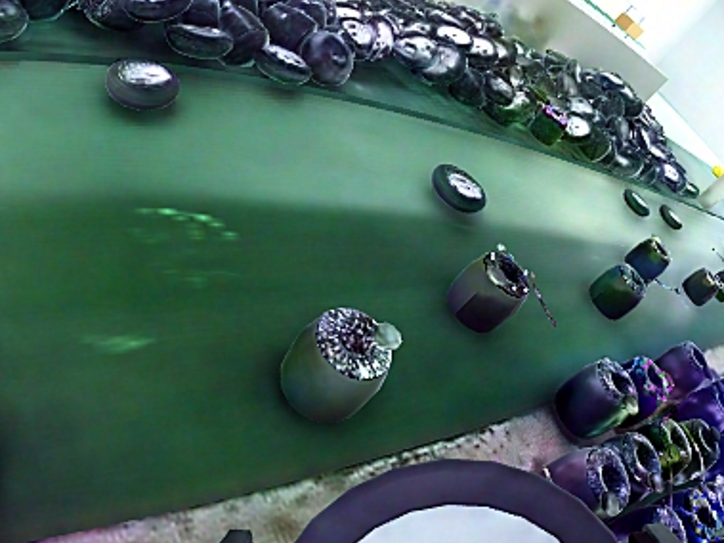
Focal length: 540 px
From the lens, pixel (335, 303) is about 35.2 cm away.
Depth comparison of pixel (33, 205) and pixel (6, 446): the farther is pixel (33, 205).
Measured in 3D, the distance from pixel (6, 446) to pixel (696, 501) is 43.8 cm.
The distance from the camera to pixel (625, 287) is 51.2 cm.
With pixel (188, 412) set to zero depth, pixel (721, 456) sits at 15.8 cm.
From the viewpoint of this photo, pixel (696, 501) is 32.1 cm away.
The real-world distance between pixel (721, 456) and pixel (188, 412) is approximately 46.7 cm.
